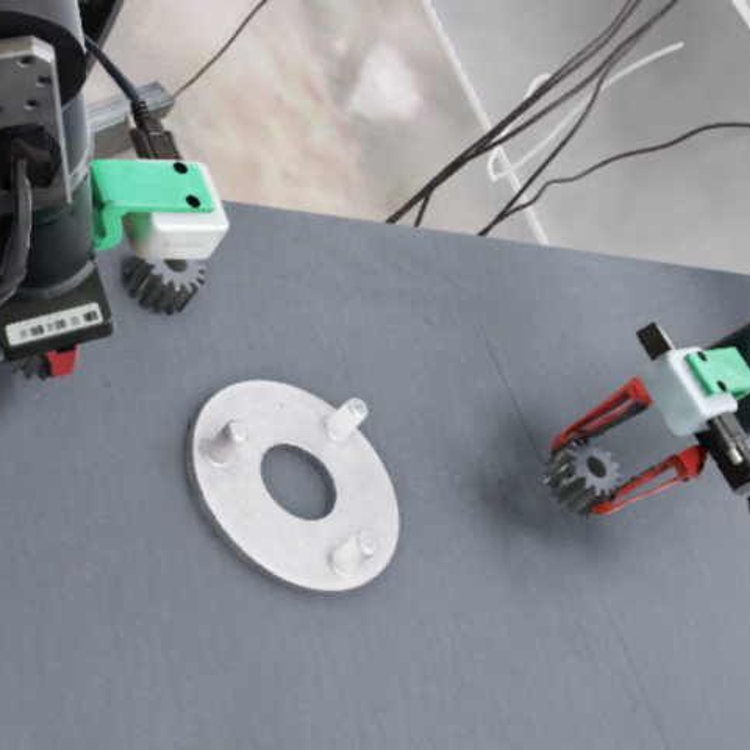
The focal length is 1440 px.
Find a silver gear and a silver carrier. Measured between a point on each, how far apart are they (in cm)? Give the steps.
Silver gear: at (580, 460), depth ≈ 87.7 cm
Silver carrier: at (250, 408), depth ≈ 83.5 cm
Gap in the image plane ≈ 20.4 cm
Depth gap = 87.7 − 83.5 = 4.2 cm
Total distance = √(gap in the image plane² + depth gap²) = √(20.4² + 4.2²) = 20.8 cm
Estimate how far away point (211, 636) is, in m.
0.738
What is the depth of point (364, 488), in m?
0.845
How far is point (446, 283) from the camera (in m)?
1.016
